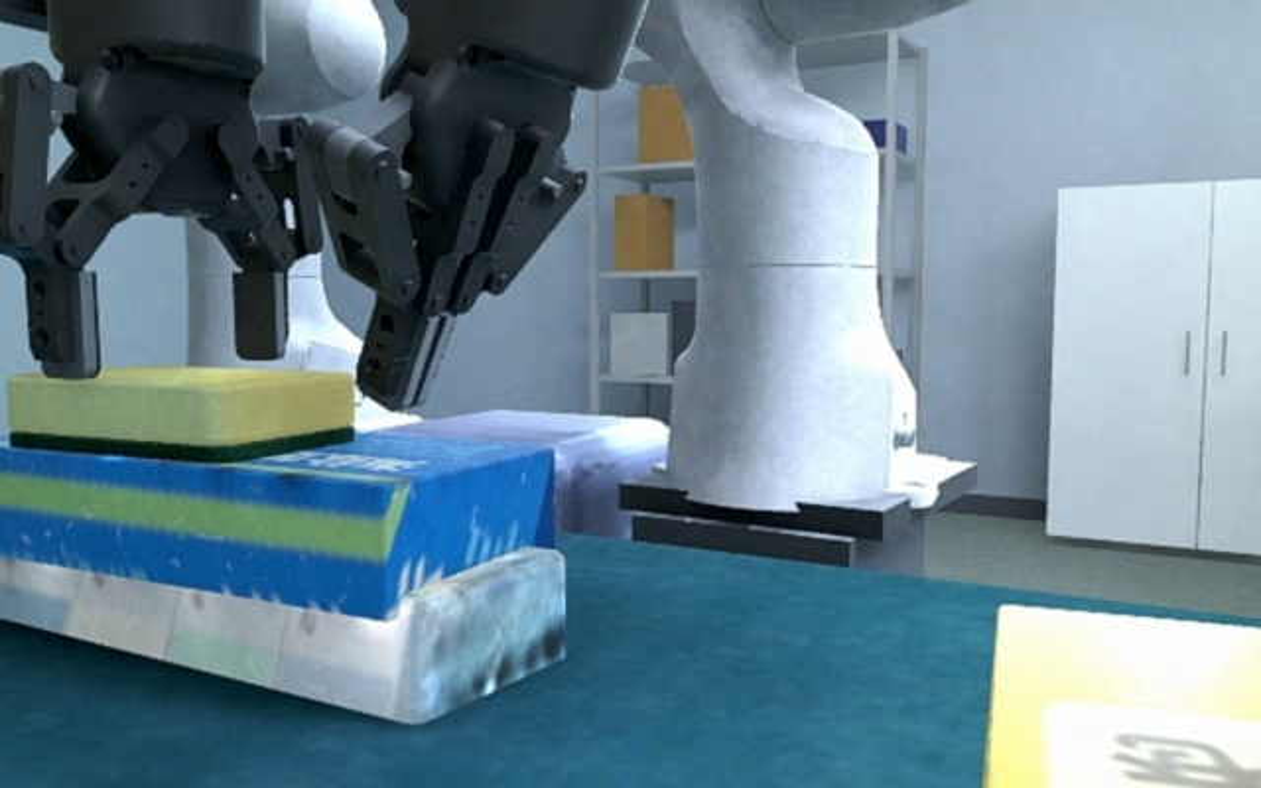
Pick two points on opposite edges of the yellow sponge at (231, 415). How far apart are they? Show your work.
Real span ≈ 12.5 cm
Edges: (7, 415), (354, 415)
Apparent span = 354 - 7 = 347 px
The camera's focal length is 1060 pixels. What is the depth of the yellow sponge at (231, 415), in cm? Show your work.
Distance = focal length * real span / apparent span = 1060 * 12.5 / 347 = 38.2 cm
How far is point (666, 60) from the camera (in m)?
0.652
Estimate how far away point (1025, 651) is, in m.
0.199
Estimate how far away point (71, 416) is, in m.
0.379
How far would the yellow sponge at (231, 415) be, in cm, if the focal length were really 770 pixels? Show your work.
Distance = focal length * real span / apparent span = 770 * 12.5 / 347 = 27.7 cm
